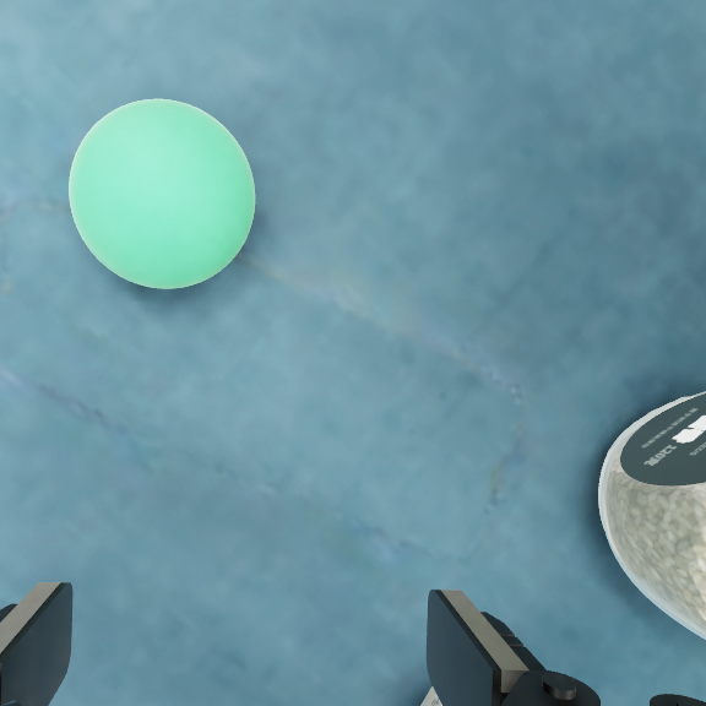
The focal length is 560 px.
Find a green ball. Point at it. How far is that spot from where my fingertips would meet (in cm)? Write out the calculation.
Where the fingertips would meet: at (251, 613), depth ≈ 14.1 cm
Green ball: at (183, 175), depth ≈ 16.9 cm
Ahead = object depth - fingertip depth = 16.9 - 14.1 = 2.8 cm
Right of the fingertips ≈ -2.2 cm
Down from the fingertips ≈ -11.8 cm
Straight-line distance = √(ahead² + right² + down²) = √(2.8² + (-2.2)² + (-11.8)²) = 12.3 cm
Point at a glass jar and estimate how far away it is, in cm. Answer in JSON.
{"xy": [700, 456], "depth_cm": 19.0}
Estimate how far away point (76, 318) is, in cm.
22.9
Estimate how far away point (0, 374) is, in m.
0.227
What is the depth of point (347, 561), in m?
0.235
